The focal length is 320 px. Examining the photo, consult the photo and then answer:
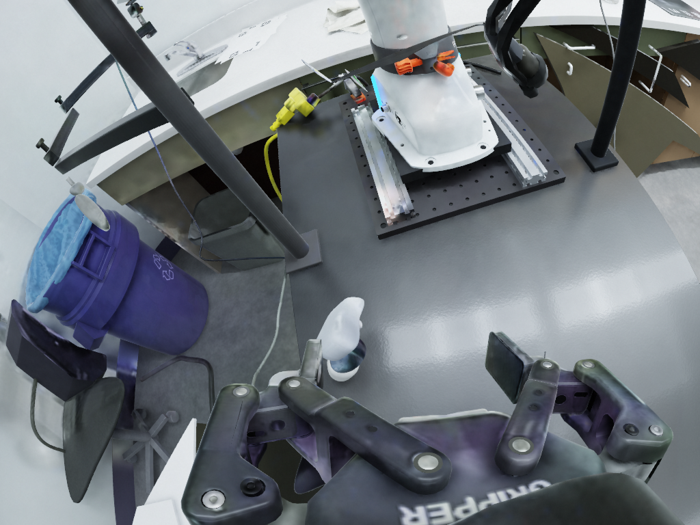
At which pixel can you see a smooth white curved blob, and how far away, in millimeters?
[340,342], 262 millimeters

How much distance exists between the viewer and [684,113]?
2.420ft

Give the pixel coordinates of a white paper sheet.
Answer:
[240,46]

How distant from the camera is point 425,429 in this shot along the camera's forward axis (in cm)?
8.5

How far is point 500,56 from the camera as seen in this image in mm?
102

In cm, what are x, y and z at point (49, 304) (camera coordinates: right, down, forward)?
(-109.5, 15.3, 81.8)

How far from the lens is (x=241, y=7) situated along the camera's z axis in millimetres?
965

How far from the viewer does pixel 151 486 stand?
1092 mm

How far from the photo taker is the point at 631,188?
14.12 inches

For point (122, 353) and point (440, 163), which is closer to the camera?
point (440, 163)

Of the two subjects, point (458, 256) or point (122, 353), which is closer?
point (458, 256)

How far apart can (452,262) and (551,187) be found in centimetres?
19.7

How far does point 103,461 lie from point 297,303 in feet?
5.417

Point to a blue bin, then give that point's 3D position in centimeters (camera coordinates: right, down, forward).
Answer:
(106, 264), at (-88.2, 0.6, 95.0)

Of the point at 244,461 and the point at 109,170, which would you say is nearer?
the point at 244,461

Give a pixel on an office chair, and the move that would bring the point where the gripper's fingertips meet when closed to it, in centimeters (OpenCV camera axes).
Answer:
[94, 427], offset (-101.8, 59.7, 70.0)

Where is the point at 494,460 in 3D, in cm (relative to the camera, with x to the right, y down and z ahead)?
(3.8, 5.2, 6.9)

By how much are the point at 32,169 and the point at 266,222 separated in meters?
1.518

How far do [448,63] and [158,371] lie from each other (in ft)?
5.916

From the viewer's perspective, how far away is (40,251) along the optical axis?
100.0 centimetres

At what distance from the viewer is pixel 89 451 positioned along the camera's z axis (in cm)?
82.5
